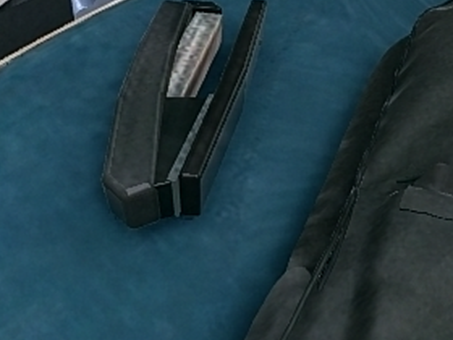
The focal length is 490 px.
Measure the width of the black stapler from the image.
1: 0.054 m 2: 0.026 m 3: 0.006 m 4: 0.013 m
1
